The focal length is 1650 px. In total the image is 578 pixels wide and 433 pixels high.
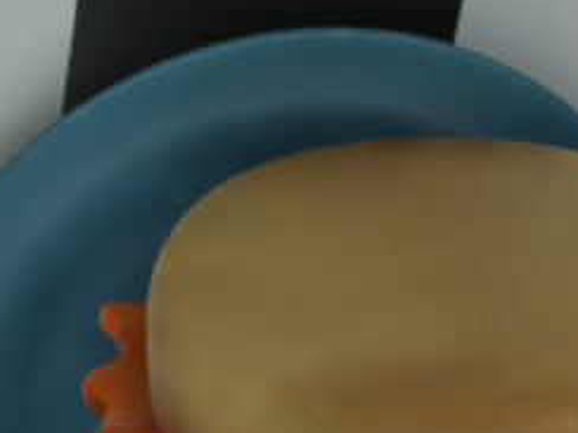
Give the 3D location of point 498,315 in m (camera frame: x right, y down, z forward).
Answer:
(0.020, 0.010, 0.159)

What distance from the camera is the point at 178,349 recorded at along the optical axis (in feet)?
0.518

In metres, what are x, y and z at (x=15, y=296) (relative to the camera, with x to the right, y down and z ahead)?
(-0.034, 0.010, 0.203)

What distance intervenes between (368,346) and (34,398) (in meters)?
0.070

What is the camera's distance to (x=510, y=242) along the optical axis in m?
0.174

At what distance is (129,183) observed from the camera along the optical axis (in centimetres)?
19.9

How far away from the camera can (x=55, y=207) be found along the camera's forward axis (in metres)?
0.198

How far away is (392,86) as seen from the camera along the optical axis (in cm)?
19.8

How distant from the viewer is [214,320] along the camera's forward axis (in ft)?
0.530

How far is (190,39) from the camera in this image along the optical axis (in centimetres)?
20.3

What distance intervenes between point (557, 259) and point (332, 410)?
36 mm

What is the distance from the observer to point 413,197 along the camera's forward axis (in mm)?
185

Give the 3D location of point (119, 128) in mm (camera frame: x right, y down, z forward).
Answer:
(-20, -10, 195)

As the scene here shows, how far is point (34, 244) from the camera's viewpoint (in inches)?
7.86
